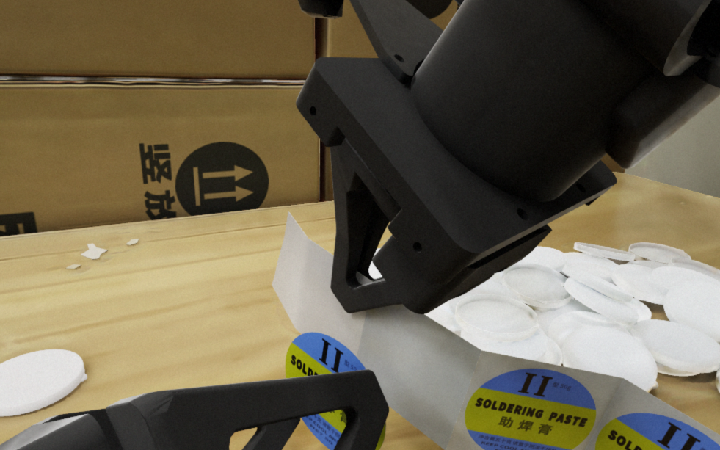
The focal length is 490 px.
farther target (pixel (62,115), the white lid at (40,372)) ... Pixel (62,115)
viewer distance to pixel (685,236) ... 559 mm
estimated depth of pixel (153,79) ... 573 mm
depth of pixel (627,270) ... 422 mm
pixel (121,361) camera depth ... 318 mm
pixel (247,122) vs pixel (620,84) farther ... Pixel (247,122)
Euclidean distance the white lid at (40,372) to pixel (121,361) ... 43 mm
